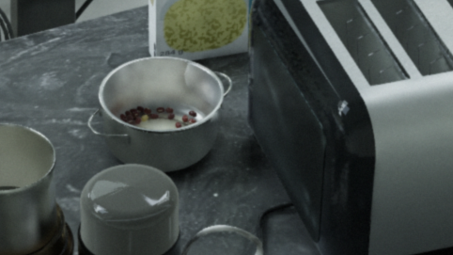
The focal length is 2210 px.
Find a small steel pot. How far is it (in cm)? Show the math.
Position in the image: (117, 94)
Opposite edges: (98, 93), (216, 130)
Apparent size = sqrt((216 - 98)^2 + (130 - 93)^2) = 124 px
Physical size: about 11.7 cm
Depth = focal length * physical size / apparent size = 2210 * 11.7 / 124 = 208.5 cm
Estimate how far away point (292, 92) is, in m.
1.932
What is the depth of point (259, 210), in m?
2.029
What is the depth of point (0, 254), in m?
1.779
